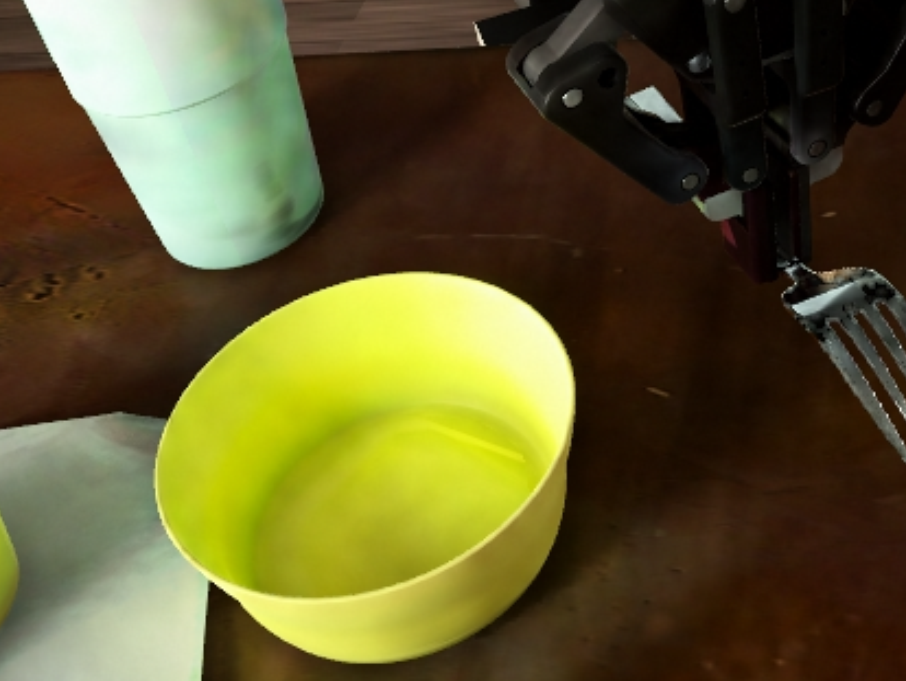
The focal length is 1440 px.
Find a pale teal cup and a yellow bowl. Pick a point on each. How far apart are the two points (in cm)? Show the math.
Pale teal cup: at (158, 53), depth ≈ 47.7 cm
Yellow bowl: at (289, 482), depth ≈ 44.9 cm
Gap across the image ≈ 14.4 cm
Depth gap = 47.7 − 44.9 = 2.8 cm
Total distance = √(gap across the image² + depth gap²) = √(14.4² + 2.8²) = 14.7 cm
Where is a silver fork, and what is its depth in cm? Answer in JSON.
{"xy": [863, 290], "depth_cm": 38.4}
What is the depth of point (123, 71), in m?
0.481
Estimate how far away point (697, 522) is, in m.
0.411
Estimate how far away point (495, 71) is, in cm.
61.9
